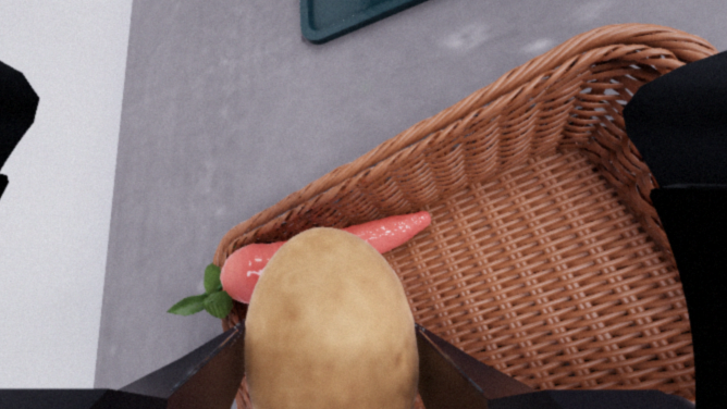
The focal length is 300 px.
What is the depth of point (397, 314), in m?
0.102
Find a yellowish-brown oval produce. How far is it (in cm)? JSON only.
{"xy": [354, 305], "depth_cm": 9.7}
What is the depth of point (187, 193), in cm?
35.4
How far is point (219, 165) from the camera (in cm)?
33.6
